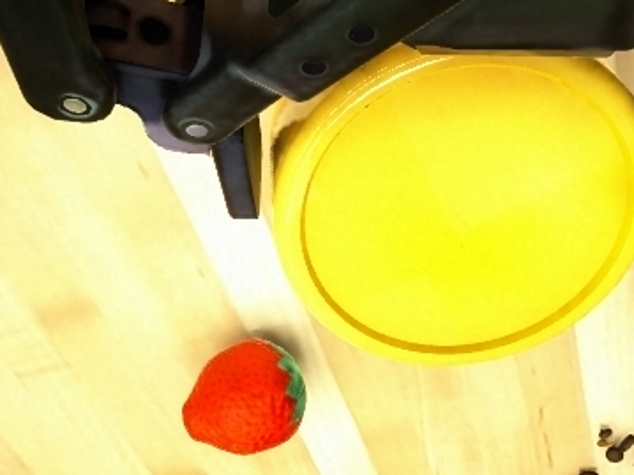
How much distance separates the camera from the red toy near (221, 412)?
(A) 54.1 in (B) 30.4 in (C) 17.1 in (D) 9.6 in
D
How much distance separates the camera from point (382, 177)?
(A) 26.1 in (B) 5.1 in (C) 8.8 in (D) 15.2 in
B
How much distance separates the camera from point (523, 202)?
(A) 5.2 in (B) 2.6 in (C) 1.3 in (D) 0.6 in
A
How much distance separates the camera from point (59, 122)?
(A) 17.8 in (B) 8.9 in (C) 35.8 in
B
